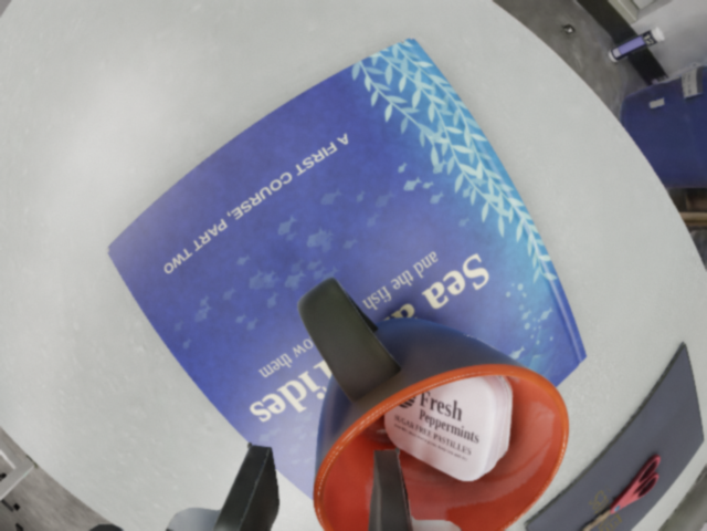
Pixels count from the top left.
The range offset of the red scissors at (630, 490) beyond the spot at (432, 241) is 6.8 cm.
From where the picture was taken, the spot at (548, 521) is about 23.5 cm away.
For the spot at (689, 283) versus the spot at (31, 392), closer to the camera is the spot at (31, 392).
When the spot at (160, 516) and the spot at (344, 361) are compared by camera distance, the farther is the spot at (160, 516).
The camera is separated from the spot at (582, 375) by 22.1 cm.
The real-world distance between the spot at (160, 516) and the red scissors at (630, 490) is approximately 53.4 cm.
